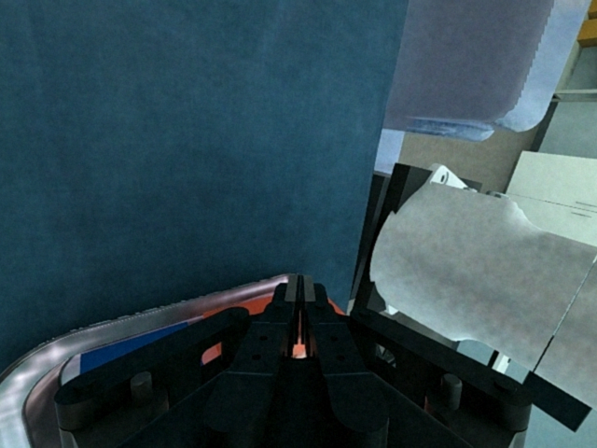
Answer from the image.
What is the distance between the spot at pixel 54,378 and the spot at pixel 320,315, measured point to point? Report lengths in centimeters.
The estimated distance from the spot at pixel 320,315 to the spot at pixel 54,378 is 14 cm.
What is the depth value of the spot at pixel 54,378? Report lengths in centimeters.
The distance from the camera to the spot at pixel 54,378 is 14 cm.
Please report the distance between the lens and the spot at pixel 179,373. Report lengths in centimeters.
From where the picture was taken, the spot at pixel 179,373 is about 8 cm away.
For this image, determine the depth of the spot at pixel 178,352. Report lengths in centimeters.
The camera sees the spot at pixel 178,352 at a depth of 8 cm.
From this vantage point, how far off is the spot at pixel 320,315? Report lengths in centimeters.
From the viewpoint of this photo, the spot at pixel 320,315 is 10 cm away.
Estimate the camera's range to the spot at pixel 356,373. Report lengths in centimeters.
Looking through the camera, the spot at pixel 356,373 is about 6 cm away.
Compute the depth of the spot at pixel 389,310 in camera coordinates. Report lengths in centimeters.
The depth of the spot at pixel 389,310 is 31 cm.
